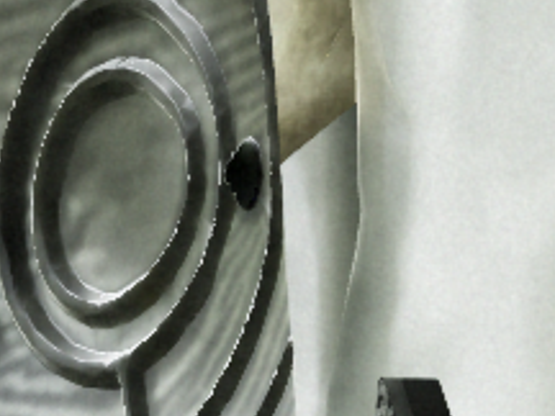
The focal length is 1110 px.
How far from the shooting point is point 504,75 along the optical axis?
0.192 m

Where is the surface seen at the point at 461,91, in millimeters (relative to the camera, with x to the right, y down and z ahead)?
(29, -19, 186)

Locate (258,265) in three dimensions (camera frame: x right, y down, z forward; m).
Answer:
(-0.003, 0.008, 0.161)

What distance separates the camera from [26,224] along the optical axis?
117mm

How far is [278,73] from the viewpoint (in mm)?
190

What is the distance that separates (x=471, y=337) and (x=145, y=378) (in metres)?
0.082

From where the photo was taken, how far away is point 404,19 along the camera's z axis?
16.9cm

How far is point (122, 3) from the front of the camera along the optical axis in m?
0.129

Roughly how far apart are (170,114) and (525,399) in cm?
11.2

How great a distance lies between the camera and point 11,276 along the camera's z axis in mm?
118

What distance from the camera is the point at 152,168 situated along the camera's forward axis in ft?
0.444

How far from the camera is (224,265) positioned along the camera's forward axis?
6.03 inches

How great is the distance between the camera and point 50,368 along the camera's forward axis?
0.405 feet

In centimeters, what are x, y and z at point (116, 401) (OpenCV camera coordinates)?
(-2.0, 2.4, 13.5)
